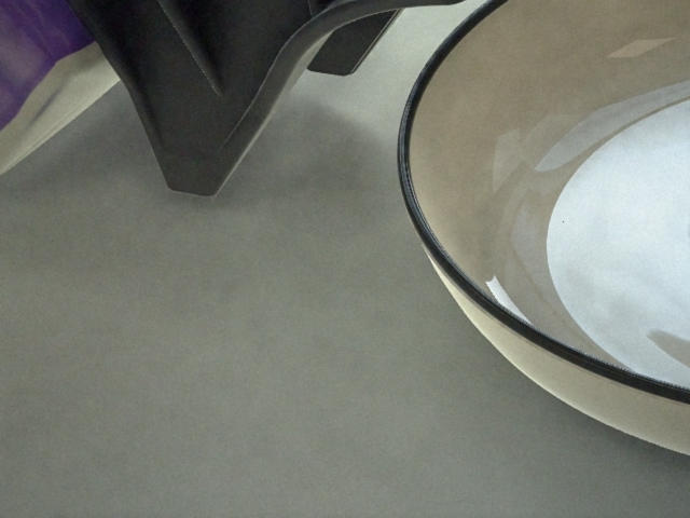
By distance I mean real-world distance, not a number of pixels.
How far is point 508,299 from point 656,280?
30 mm

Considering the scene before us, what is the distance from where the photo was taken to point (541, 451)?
506 millimetres

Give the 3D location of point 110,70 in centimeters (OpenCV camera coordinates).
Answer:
(-4.9, -3.9, 57.0)

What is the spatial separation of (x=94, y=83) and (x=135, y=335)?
58 mm

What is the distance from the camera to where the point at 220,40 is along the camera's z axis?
53.8 cm

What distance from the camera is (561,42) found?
58.4 centimetres

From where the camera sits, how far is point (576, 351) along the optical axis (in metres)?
0.472

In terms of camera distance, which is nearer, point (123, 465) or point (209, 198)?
point (123, 465)

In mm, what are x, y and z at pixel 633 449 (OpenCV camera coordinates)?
(53, 35, 504)

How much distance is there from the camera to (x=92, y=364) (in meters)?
0.540

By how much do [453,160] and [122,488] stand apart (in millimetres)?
99

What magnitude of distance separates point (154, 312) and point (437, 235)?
2.59 inches

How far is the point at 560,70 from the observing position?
22.96 inches

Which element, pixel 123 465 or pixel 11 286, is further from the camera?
pixel 11 286

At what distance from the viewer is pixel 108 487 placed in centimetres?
50.8

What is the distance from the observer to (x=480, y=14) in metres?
0.568

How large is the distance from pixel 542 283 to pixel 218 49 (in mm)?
79

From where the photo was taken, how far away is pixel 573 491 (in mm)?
496

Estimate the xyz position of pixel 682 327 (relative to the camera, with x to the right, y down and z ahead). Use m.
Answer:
(0.064, 0.013, 0.518)

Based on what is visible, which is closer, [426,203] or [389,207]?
[426,203]

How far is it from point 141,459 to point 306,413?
3.3 cm
